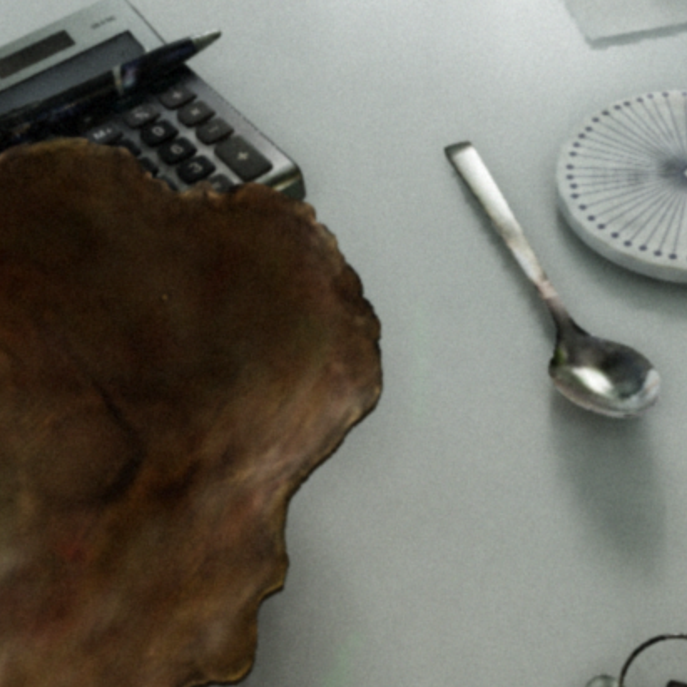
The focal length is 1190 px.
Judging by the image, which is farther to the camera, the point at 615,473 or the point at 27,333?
the point at 27,333

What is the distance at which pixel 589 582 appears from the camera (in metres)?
0.361

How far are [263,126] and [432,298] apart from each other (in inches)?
4.90

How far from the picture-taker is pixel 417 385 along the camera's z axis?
1.355 feet

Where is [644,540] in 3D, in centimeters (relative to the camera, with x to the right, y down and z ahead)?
(9.2, 6.0, 36.7)

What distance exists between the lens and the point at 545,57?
52.2 cm

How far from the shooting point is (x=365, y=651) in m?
0.354

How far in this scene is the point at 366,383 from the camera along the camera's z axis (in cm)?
35.9

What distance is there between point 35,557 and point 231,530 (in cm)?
7.1

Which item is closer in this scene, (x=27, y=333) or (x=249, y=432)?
(x=249, y=432)

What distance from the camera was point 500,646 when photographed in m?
0.351

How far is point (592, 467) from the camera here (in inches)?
15.18

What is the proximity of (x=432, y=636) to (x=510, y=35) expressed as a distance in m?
0.292

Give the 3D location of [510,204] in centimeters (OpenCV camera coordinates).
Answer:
(6.6, -5.5, 46.5)

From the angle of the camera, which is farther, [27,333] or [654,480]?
[27,333]

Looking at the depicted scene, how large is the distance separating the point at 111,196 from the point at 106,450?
9.1cm

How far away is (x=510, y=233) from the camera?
44.8cm
